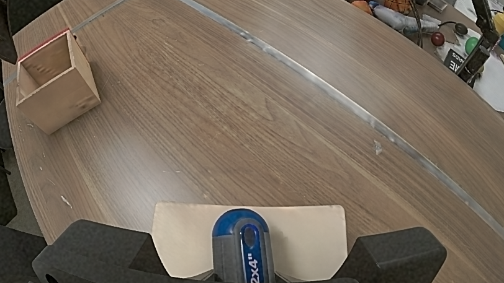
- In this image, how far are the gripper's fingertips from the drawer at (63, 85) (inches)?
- 13.1 inches
